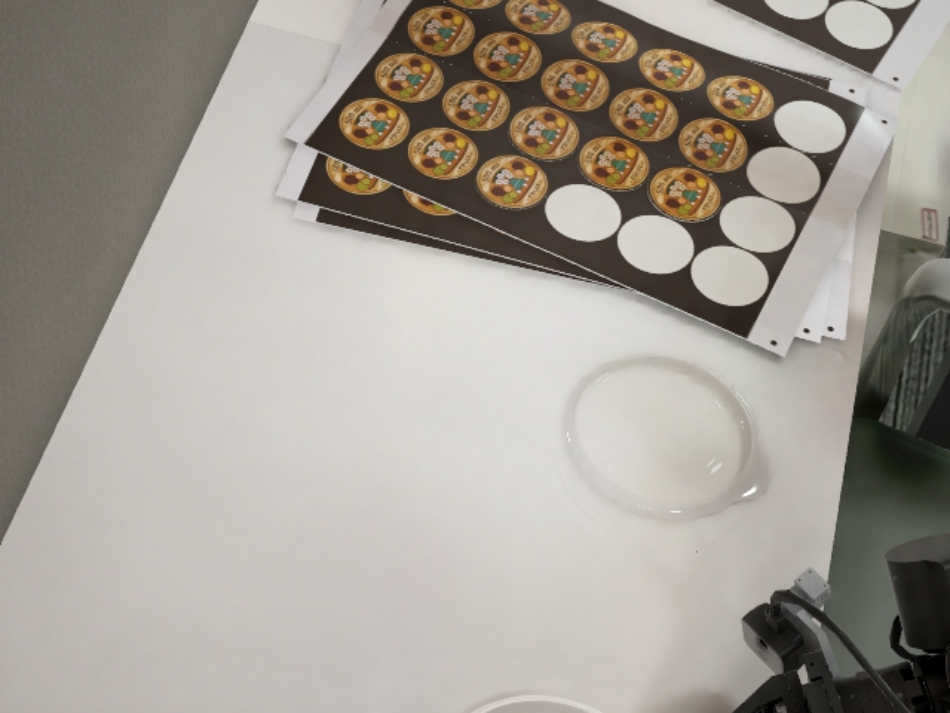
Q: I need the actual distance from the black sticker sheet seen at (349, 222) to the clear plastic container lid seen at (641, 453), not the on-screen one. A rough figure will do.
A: 1 ft
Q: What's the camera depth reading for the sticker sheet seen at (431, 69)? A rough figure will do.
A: 5 ft
